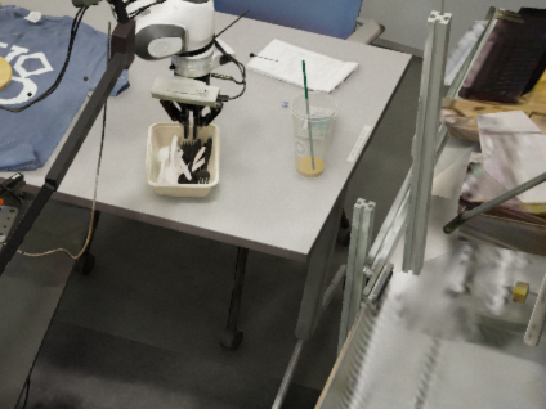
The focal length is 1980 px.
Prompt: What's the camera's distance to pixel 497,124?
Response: 4.18 m

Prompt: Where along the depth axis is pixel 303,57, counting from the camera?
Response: 4.51 m

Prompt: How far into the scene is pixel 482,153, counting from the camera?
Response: 4.11 m

